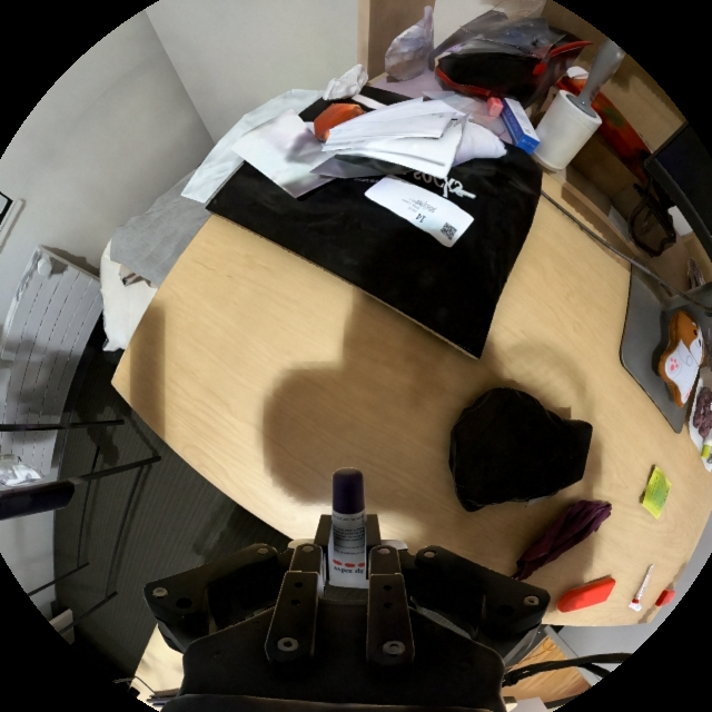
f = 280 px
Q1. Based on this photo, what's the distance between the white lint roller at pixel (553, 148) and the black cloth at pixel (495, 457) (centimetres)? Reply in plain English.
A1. The distance is about 38.2cm.

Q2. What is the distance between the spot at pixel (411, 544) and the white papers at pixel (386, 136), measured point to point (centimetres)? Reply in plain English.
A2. Roughly 37.1cm in a straight line.

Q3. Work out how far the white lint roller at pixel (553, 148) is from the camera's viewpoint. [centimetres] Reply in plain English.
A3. Around 22.8cm.

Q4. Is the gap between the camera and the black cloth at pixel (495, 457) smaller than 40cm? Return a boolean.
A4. True

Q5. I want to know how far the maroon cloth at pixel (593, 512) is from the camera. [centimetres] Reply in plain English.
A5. The depth is 20.9cm.

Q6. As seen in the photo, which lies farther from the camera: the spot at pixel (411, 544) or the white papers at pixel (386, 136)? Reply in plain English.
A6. The spot at pixel (411, 544) lies farther out.

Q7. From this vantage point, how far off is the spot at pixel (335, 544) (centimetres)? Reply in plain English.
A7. Approximately 12.9cm.

